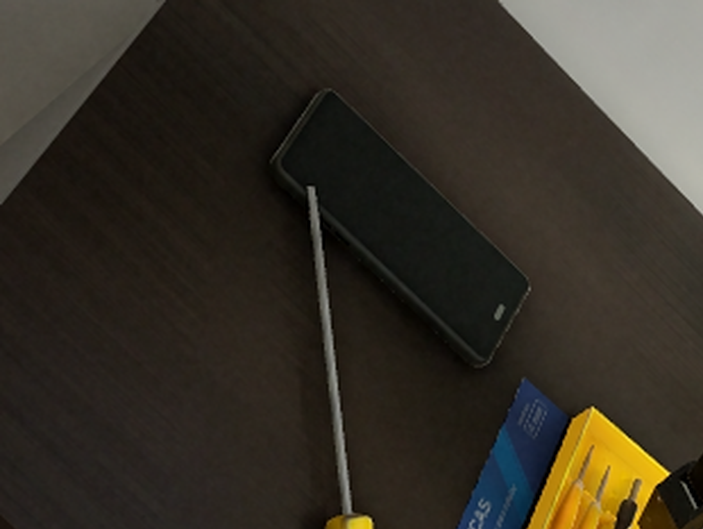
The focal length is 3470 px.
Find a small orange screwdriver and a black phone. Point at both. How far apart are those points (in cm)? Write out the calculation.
Small orange screwdriver: pixel (563, 518), depth ≈ 173.4 cm
Black phone: pixel (354, 166), depth ≈ 174.3 cm
Offset in the image plane ≈ 20.5 cm
Depth offset = 174.3 − 173.4 = 0.9 cm
Total distance = √(offset in the image plane² + depth offset²) = √(20.5² + 0.9²) = 20.5 cm
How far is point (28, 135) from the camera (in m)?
1.98
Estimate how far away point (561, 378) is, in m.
1.80
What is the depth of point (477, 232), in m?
1.78
